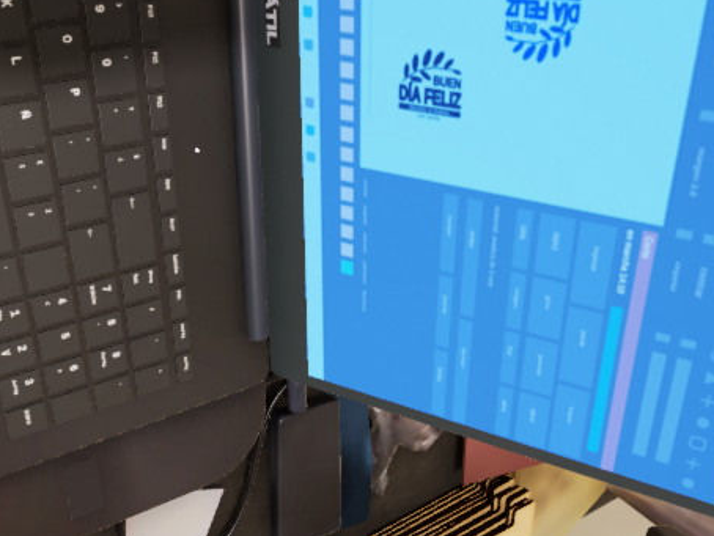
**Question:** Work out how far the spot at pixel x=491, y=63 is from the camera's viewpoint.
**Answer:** 12.9in

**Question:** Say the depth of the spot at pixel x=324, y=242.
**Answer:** 15.6in

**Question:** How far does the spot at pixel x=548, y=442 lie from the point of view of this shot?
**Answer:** 14.7in

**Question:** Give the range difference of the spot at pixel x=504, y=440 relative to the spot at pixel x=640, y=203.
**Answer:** 2.6in

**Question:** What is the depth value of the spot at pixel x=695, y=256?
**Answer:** 12.4in

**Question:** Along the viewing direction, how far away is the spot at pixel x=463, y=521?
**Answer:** 23.2in

